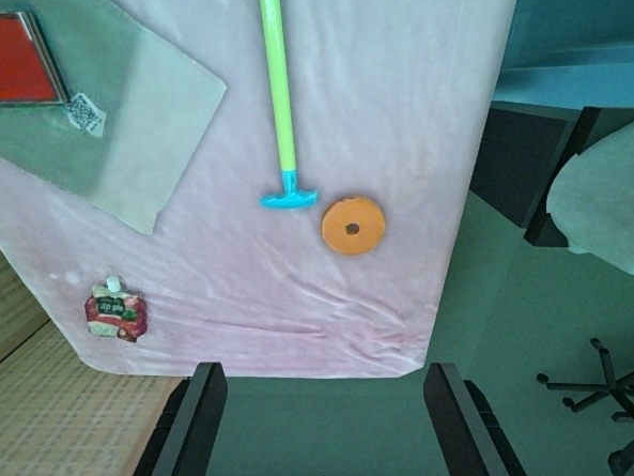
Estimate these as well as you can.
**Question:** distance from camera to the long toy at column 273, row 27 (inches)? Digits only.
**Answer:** 10.0

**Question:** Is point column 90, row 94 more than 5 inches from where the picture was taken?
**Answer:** yes

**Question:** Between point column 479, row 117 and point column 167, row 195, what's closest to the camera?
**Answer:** point column 479, row 117

